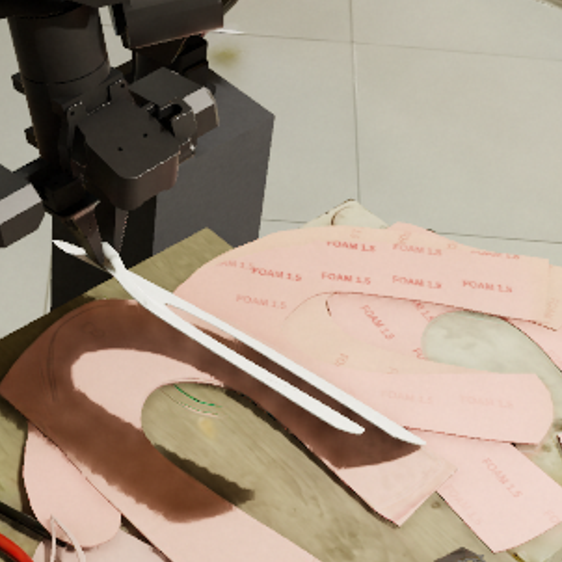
Query: Does the pink foam offcut sheet at pixel (315, 265) appear deeper in the image than point (315, 4)?
A) No B) Yes
Result: A
Query: How far away from the viewer does point (66, 445) sit?
A) 1.25 m B) 4.47 m C) 2.36 m
Result: A
Query: Of point (17, 300) and point (347, 438), is the latter farther from the camera?
A) Yes B) No
Result: B
